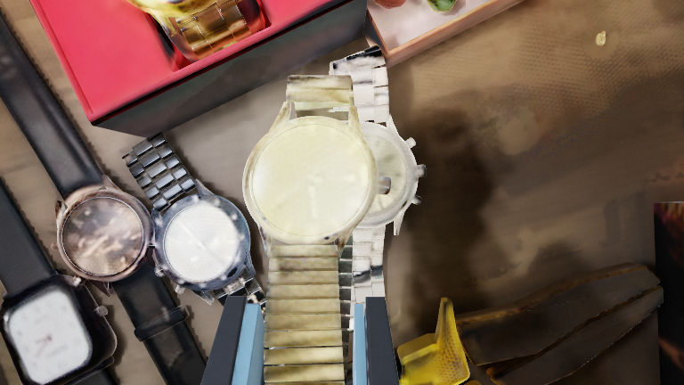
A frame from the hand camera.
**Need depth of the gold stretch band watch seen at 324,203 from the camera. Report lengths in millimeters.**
around 124 mm

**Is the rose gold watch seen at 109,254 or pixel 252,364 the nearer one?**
pixel 252,364

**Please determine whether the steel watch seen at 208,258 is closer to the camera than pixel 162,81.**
no

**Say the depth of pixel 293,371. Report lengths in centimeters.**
around 10.5 cm

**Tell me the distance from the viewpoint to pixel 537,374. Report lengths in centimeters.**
around 19.4 cm

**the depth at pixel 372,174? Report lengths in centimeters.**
around 12.5 cm

